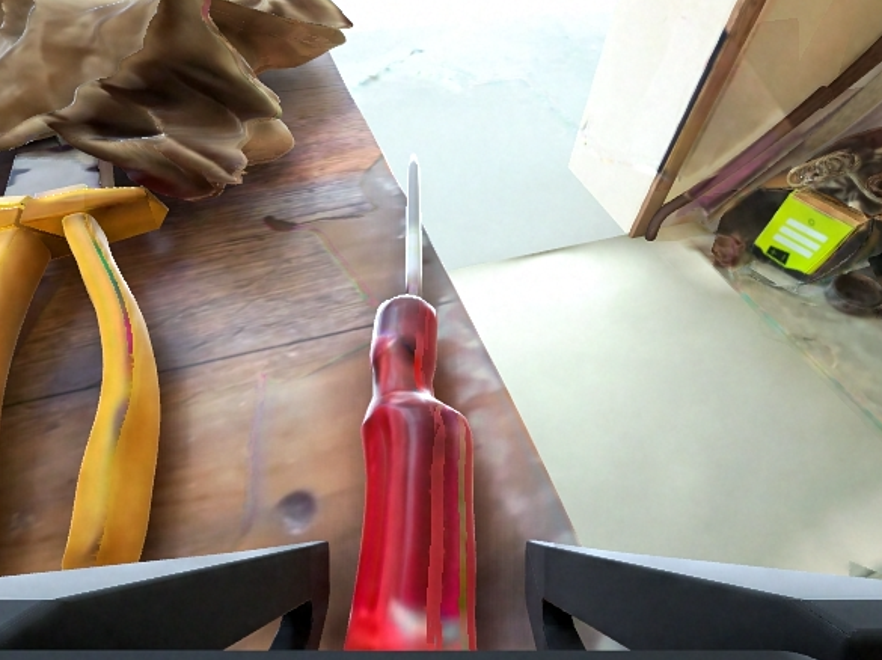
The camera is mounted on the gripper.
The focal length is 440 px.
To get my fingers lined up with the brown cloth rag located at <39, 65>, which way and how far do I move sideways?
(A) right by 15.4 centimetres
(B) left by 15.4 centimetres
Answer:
(B)
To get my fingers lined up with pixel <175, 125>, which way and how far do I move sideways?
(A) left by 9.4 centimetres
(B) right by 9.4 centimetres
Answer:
(A)
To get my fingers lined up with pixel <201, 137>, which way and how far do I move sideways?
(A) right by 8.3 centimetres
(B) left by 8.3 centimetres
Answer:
(B)
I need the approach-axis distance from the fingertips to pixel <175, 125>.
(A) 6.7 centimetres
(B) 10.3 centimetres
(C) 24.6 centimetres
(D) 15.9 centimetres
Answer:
(A)
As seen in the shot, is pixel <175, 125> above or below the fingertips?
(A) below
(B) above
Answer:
(B)
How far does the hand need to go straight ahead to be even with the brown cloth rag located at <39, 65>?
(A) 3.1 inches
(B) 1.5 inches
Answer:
(A)
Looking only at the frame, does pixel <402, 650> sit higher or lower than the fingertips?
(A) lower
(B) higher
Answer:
(A)
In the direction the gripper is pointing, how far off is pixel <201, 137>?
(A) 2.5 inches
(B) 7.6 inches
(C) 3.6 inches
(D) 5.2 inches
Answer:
(A)
